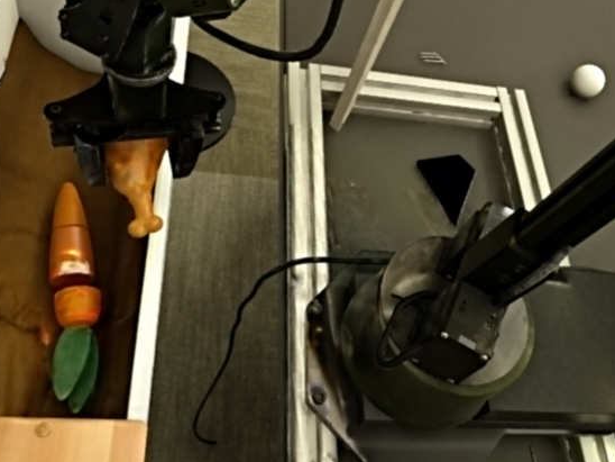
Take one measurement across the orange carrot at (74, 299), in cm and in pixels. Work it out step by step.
True span ≈ 14.7 cm
Endpoints: (73, 226), (78, 411)
Apparent span = √((78 − 73)² + (411 − 226)²) = 185 px
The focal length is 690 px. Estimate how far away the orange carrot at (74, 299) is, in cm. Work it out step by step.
Depth = focal length × true span ÷ apparent span = 690 × 14.7 ÷ 185 = 54.8 cm
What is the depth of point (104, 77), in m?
0.410
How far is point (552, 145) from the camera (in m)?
0.663
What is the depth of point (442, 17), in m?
0.730
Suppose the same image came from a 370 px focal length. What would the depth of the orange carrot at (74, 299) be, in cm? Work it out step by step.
Depth = focal length × true span ÷ apparent span = 370 × 14.7 ÷ 185 = 29.4 cm
